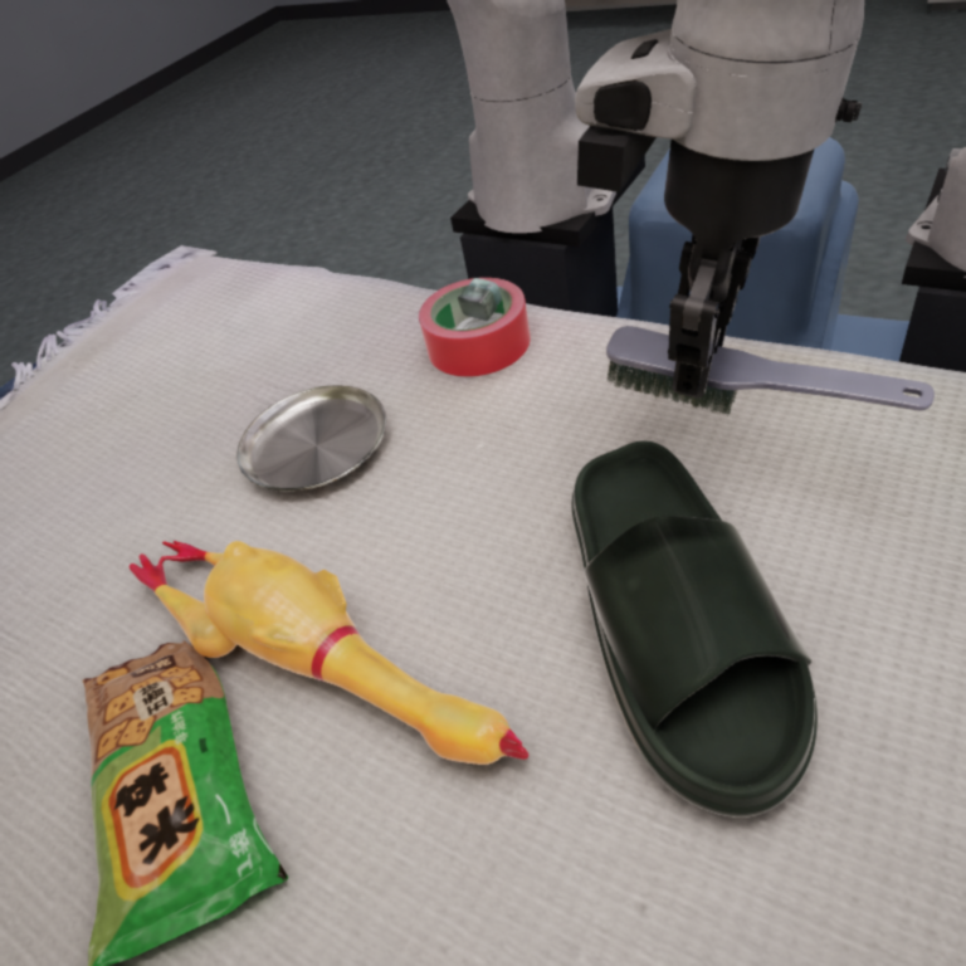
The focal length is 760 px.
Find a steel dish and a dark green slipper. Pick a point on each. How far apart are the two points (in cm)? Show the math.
Steel dish: at (354, 425), depth ≈ 69.8 cm
Dark green slipper: at (689, 648), depth ≈ 41.5 cm
Offset across the image ≈ 27.1 cm
Depth offset = 69.8 - 41.5 = 28.3 cm
Straight-line distance = √(offset across the image² + depth offset²) = √(27.1² + 28.3²) = 39.2 cm
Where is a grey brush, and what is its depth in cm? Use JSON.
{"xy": [642, 355], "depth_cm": 53.2}
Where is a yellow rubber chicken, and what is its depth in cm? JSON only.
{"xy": [250, 604], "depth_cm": 49.1}
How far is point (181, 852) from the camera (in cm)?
41.8
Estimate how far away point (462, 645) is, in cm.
51.6
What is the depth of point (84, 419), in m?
0.785
